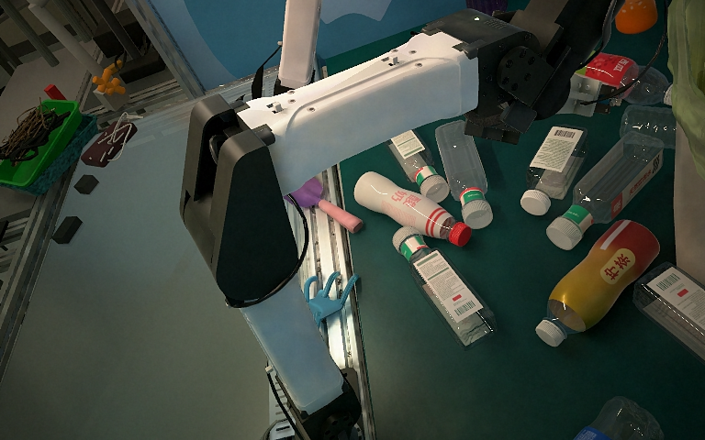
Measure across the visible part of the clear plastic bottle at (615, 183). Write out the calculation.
Actual size ~ 6.7 cm
Opposite edges: (595, 165), (631, 199)
Size in pixels = sqrt((631 - 595)**2 + (199 - 165)**2) = 50 px
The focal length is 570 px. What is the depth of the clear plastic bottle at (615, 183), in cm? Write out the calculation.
Distance from the camera = focal length * actual size / size in pixels = 570 * 6.7 / 50 = 76.4 cm
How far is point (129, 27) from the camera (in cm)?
164.1
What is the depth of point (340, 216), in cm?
93.1
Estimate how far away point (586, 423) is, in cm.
62.6
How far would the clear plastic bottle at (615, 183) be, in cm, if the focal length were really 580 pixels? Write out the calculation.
Distance from the camera = focal length * actual size / size in pixels = 580 * 6.7 / 50 = 77.7 cm
